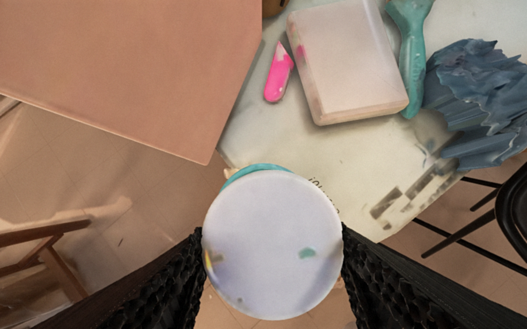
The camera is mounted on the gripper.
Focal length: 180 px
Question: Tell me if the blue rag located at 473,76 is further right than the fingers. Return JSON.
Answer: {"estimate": true}

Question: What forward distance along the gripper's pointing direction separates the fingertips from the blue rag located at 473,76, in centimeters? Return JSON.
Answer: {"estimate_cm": 10.4}

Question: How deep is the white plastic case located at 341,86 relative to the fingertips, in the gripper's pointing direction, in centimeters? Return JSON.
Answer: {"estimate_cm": 11.5}

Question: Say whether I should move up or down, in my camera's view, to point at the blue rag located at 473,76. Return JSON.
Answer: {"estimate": "up"}

